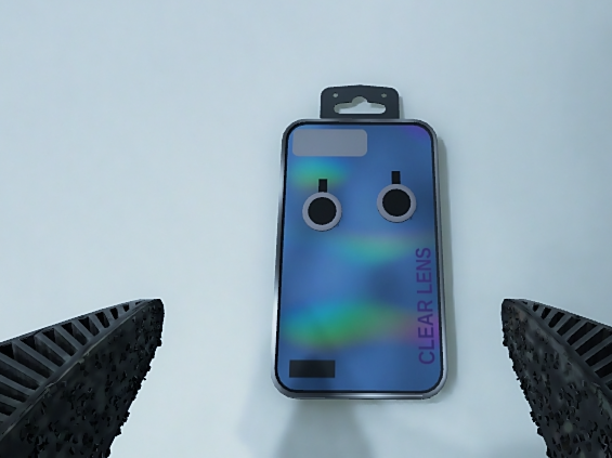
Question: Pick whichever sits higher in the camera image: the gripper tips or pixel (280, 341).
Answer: The gripper tips are higher in the camera image.

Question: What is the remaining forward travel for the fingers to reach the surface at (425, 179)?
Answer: 5.6 cm along the approach axis.

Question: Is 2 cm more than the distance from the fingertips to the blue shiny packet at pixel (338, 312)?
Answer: no

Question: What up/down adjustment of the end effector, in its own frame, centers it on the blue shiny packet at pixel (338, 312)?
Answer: You'd move 2.5 cm down.

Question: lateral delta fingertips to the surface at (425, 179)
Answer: About 2.9 cm right.

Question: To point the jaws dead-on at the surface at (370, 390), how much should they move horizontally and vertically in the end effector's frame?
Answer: Go 1.0 cm right and 4.4 cm down.

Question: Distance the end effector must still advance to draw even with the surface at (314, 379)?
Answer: The surface at (314, 379) is 1.9 cm ahead.

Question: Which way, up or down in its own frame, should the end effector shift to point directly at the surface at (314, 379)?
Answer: It's down in the gripper's frame.

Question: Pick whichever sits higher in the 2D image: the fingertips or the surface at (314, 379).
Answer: The fingertips are higher in the 2D image.

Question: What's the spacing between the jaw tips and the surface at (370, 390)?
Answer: That's about 4.8 cm.

